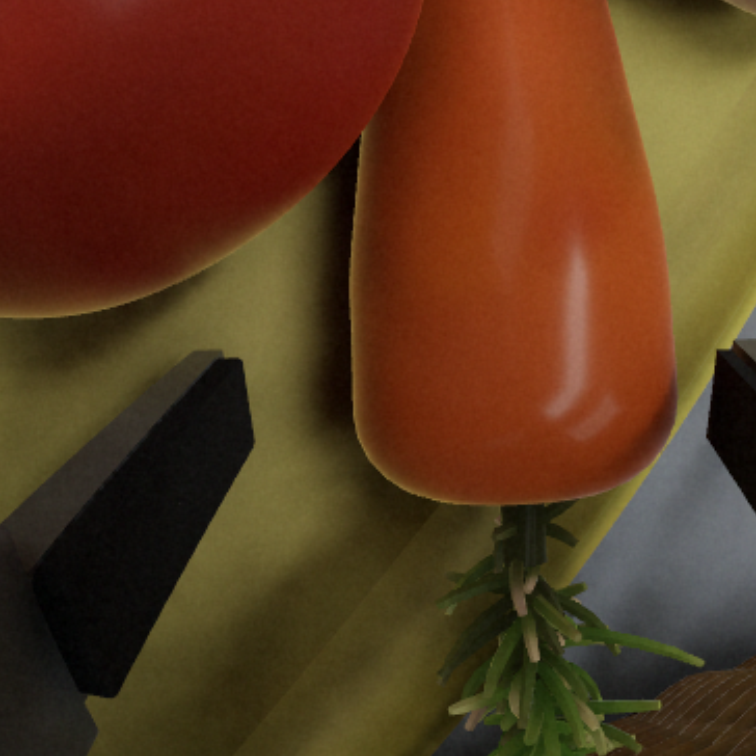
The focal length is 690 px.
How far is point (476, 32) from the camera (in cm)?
7.8
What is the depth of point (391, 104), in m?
0.083
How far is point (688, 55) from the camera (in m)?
0.135
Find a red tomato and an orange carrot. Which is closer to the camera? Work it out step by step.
Red tomato: at (115, 69), depth ≈ 3.8 cm
Orange carrot: at (447, 304), depth ≈ 7.4 cm
Compare the depths: 3.8 < 7.4
Answer: red tomato
